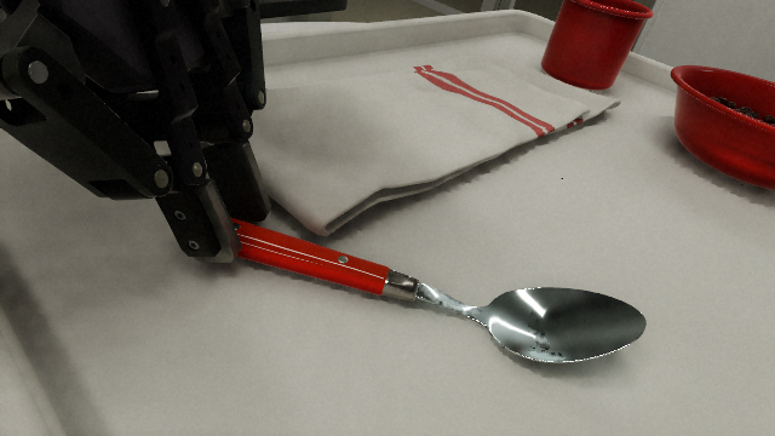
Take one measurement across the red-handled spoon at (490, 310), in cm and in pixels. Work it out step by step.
Real span ≈ 15.5 cm
Endpoints: (265, 265), (635, 340)
Span in the image = sqrt((635 - 265)^2 + (340 - 265)^2) = 378 px
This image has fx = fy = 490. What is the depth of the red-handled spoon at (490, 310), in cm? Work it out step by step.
Distance from the camera = focal length * real span / span in the image = 490 * 15.5 / 378 = 20.1 cm
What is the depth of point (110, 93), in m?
0.17
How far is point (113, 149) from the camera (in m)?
0.14
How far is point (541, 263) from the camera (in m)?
0.26
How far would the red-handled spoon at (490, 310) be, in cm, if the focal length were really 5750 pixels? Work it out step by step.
Distance from the camera = focal length * real span / span in the image = 5750 * 15.5 / 378 = 235.8 cm
